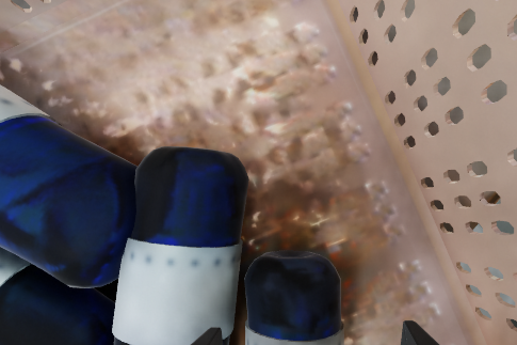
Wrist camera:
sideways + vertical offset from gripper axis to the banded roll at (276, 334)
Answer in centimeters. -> left 1.2 and down 1.0
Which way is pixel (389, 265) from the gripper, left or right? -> right
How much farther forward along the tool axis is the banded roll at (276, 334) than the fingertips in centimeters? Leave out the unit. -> 1.3
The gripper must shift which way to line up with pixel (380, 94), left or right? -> right
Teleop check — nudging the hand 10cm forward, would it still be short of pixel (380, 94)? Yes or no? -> no
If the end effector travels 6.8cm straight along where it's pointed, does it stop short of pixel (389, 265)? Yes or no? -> no
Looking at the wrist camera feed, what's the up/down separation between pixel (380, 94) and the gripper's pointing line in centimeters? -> up 5.6
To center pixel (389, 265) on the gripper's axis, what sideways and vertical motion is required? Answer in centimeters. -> right 3.0 and down 1.0
